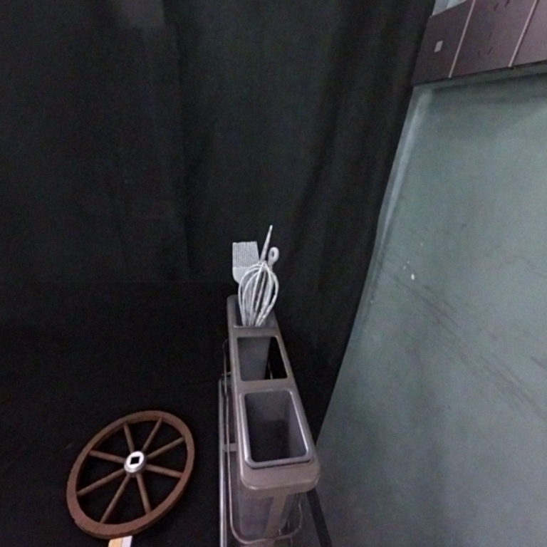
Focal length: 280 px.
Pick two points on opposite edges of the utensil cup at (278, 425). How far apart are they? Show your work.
Actual span: about 5.0 cm
Edge pixels: (242, 431), (304, 422)
Apparent span = sqrt((304 - 242)^2 + (431 - 422)^2) = 63 px
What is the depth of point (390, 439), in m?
0.553
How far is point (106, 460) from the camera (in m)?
0.347
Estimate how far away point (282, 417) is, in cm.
27.3
